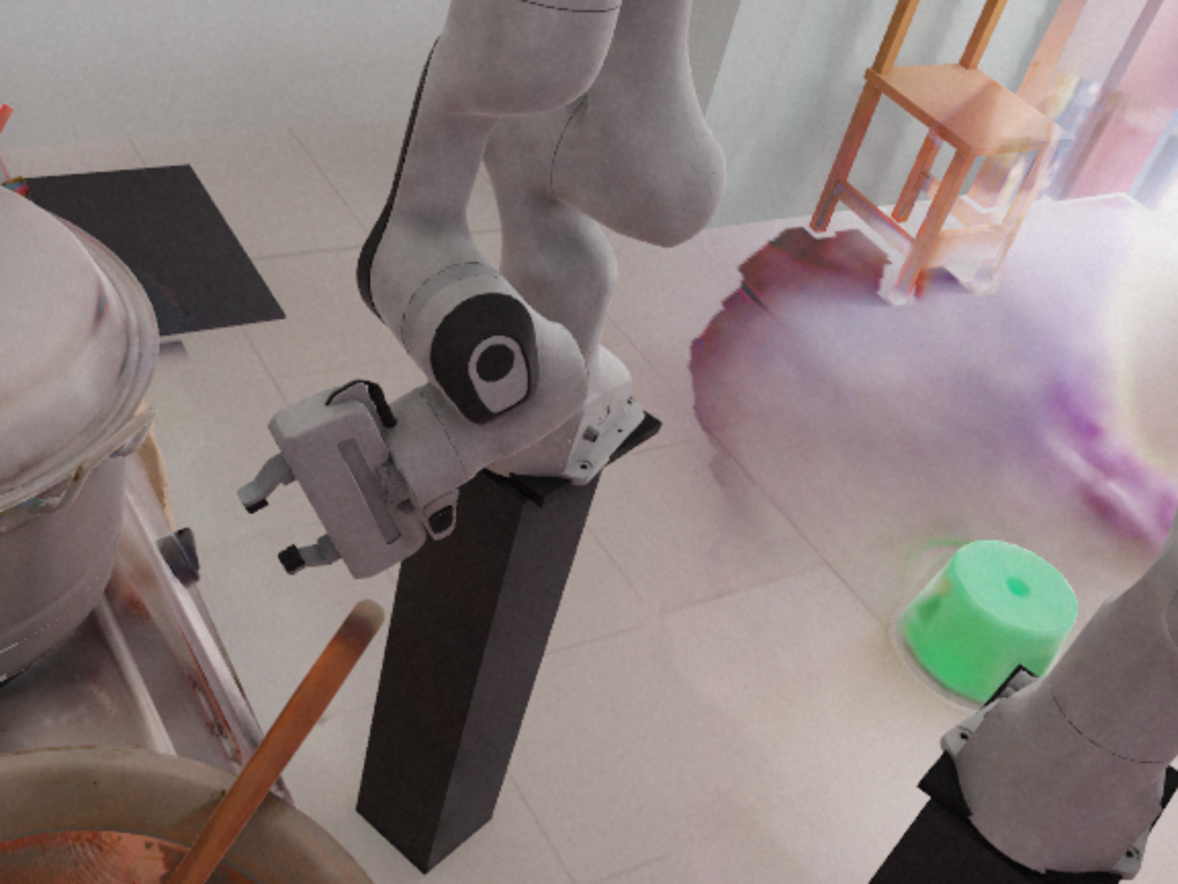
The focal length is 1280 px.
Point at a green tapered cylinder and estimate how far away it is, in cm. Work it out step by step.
Location: (980, 645)
Endpoints: (933, 689), (1047, 562)
Size in the image = sqrt((1047 - 933)^2 + (689 - 562)^2) = 171 px
True size: about 29.5 cm
Distance = focal length * true size / size in the image = 1280 * 29.5 / 171 = 220.8 cm
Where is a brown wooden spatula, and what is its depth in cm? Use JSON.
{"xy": [311, 698], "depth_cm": 74.2}
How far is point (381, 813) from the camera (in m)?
1.78
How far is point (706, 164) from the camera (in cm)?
104.7
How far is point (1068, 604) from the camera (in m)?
2.15
